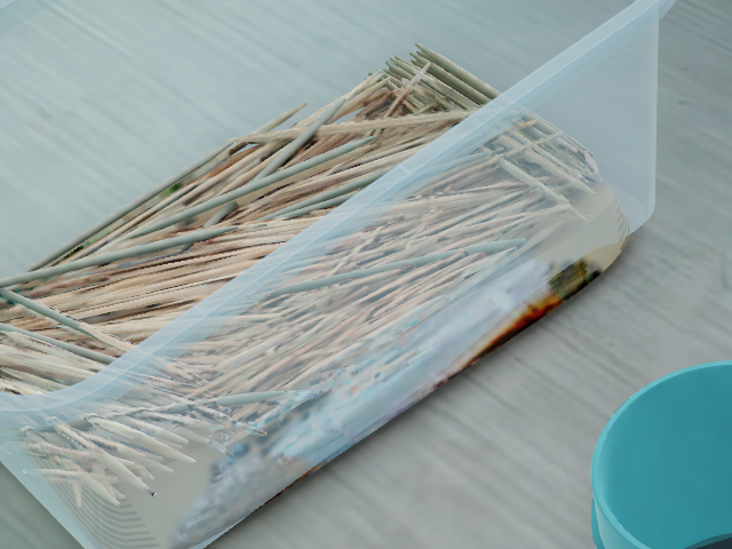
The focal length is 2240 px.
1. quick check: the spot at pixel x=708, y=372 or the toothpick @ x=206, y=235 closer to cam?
The spot at pixel x=708, y=372.
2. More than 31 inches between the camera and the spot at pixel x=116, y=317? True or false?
False.
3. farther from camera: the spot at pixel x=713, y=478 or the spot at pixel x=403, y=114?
The spot at pixel x=403, y=114.
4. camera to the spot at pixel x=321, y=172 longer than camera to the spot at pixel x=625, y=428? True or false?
True.
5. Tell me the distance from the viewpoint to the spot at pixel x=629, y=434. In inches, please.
16.3 inches.
